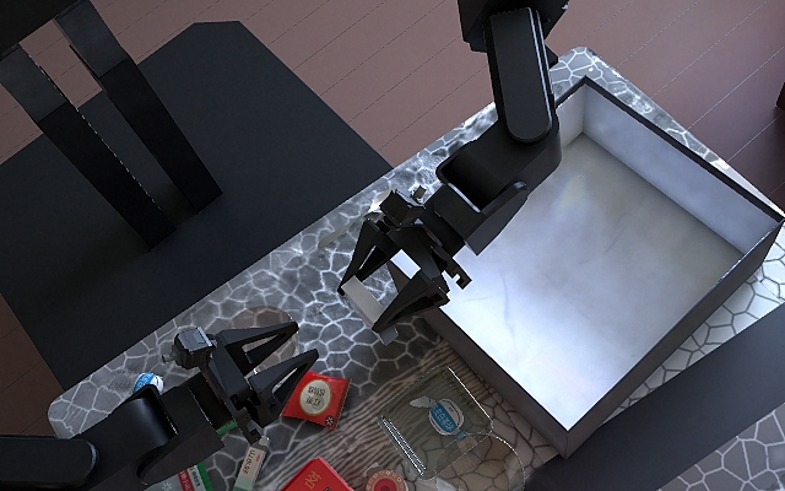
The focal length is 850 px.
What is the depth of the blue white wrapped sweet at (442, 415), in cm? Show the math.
Actual span ~ 3.5 cm
Endpoints: (433, 425), (455, 403)
Apparent span = sqrt((455 - 433)**2 + (425 - 403)**2) = 31 px
Depth = focal length * actual span / apparent span = 850 * 3.5 / 31 = 96.0 cm
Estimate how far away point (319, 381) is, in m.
1.010
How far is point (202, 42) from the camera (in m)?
1.543
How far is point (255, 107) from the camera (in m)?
1.458
